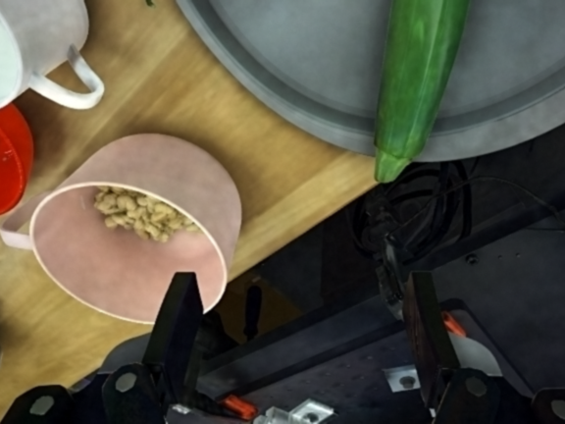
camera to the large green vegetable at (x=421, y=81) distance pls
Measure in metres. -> 0.221
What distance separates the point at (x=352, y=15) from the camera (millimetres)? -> 242
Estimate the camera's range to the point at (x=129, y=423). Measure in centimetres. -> 9.4
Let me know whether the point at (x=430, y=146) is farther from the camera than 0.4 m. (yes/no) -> no
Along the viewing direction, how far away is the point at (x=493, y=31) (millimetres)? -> 239
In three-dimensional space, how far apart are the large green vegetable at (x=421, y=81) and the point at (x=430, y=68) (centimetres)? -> 0.9
